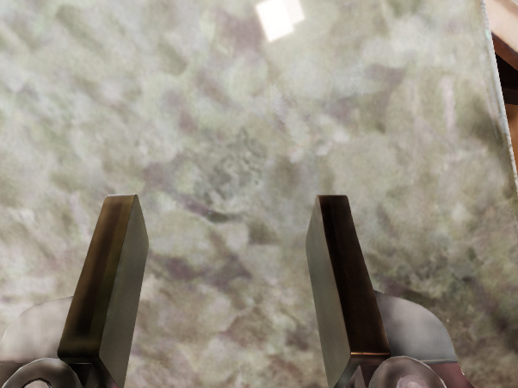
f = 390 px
point (x=510, y=354) left-right relation to gripper: Right.
left or right from the gripper to point (x=9, y=154): Left.
lateral correction for point (x=123, y=77): Left 45 millimetres.
remaining gripper advance to point (x=510, y=354): 25 millimetres.
